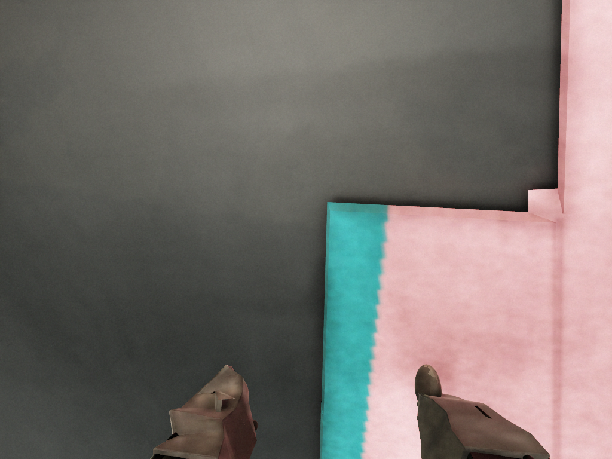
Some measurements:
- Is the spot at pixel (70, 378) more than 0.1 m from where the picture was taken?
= yes
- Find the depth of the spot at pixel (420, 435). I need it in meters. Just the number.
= 0.140
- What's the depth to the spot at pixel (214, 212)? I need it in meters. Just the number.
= 0.164
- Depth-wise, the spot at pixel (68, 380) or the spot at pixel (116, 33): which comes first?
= spot at pixel (116, 33)
